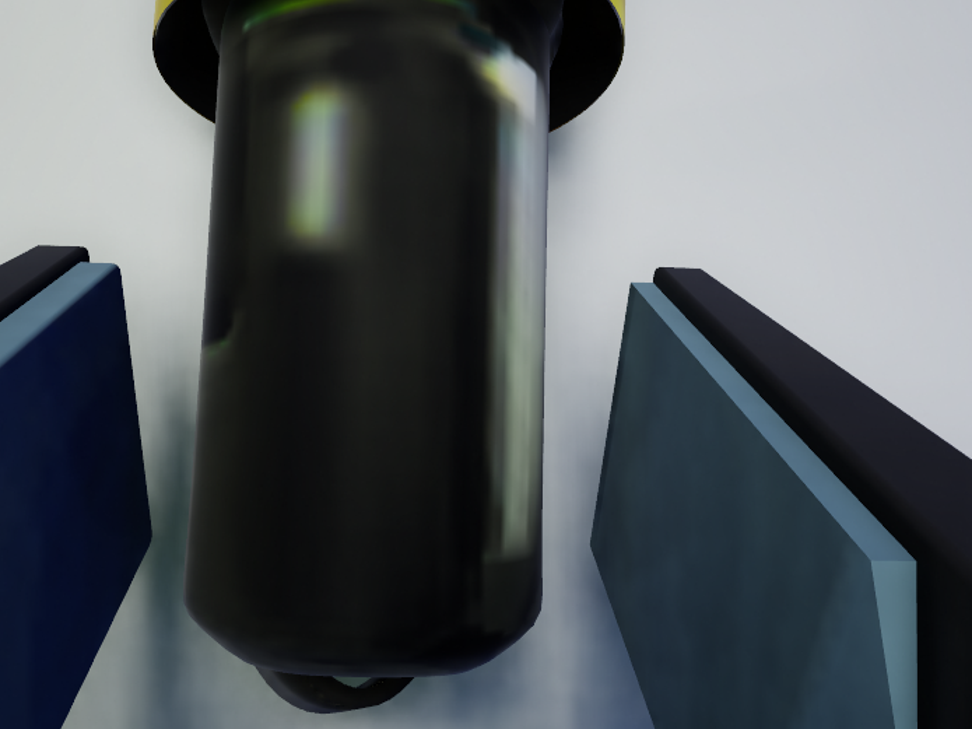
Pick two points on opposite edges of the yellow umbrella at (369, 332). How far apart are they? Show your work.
Physical span: about 3.0 cm
Opposite edges: (203, 328), (545, 338)
Apparent span = sqrt((545 - 203)^2 + (338 - 328)^2) = 342 px
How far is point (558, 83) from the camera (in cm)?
8.9
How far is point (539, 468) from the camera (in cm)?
6.8
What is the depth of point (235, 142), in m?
0.066
